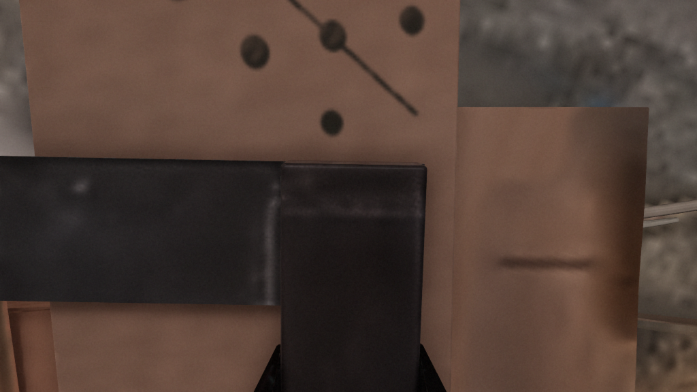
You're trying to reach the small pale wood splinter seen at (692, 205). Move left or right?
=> The answer is right.
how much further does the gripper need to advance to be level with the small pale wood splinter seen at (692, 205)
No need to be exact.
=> Approximately 4 in.
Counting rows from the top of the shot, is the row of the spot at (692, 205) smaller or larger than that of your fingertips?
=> The row number is smaller for the spot at (692, 205).
